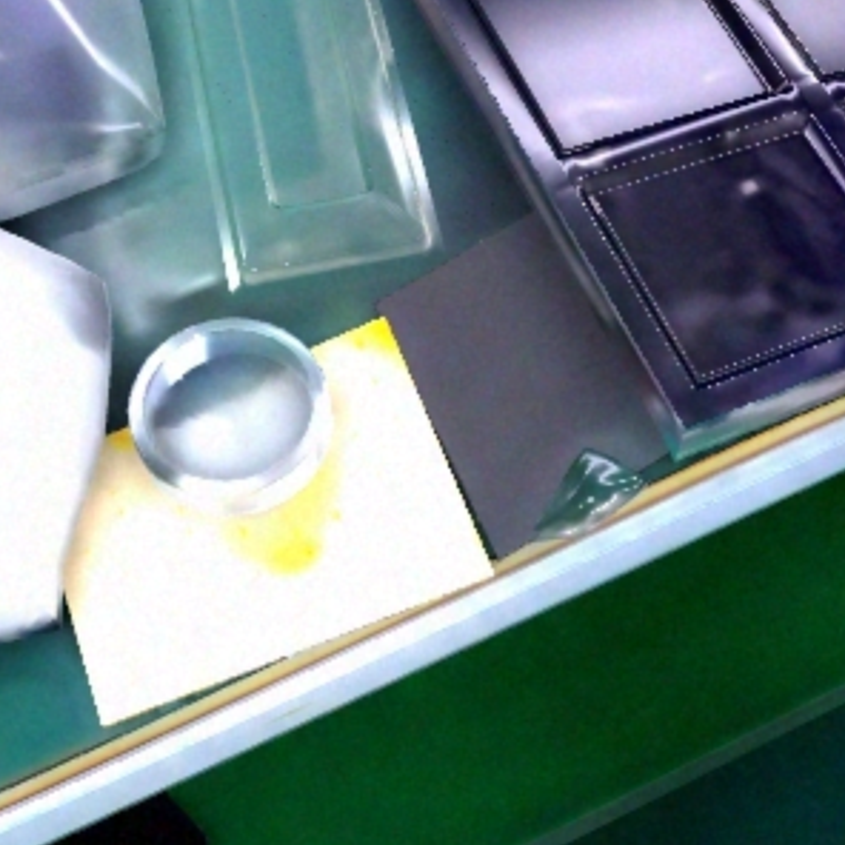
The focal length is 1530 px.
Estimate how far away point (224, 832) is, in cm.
91.9
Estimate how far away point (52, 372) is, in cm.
48.8
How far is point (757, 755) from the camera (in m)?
0.935
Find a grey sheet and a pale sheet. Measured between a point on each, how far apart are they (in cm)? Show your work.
Grey sheet: at (483, 326), depth ≈ 53.7 cm
Pale sheet: at (232, 600), depth ≈ 49.1 cm
Difference across the image ≈ 12.2 cm
Depth difference = 53.7 - 49.1 = 4.6 cm
Distance = sqrt(difference across the image^2 + depth difference^2) = sqrt(12.2^2 + 4.6^2) = 13.0 cm
